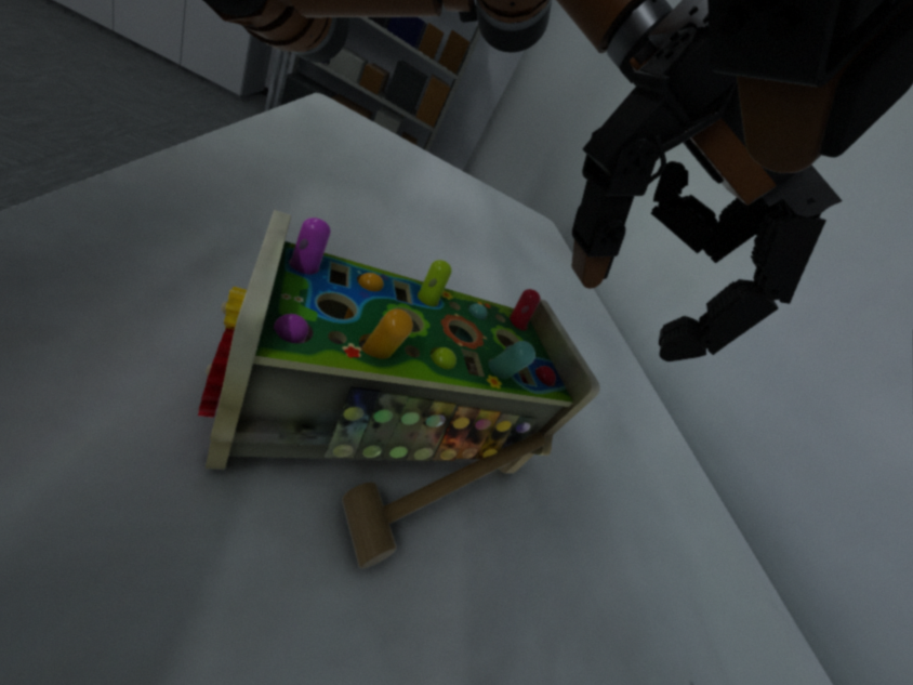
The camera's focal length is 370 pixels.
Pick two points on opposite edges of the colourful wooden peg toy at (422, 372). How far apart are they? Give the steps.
True span: about 24.5 cm
Edges: (222, 335), (587, 404)
Span in the image = sqrt((587 - 222)^2 + (404 - 335)^2) = 371 px
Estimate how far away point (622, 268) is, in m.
0.947
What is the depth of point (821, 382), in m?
0.495
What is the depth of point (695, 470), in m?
0.529
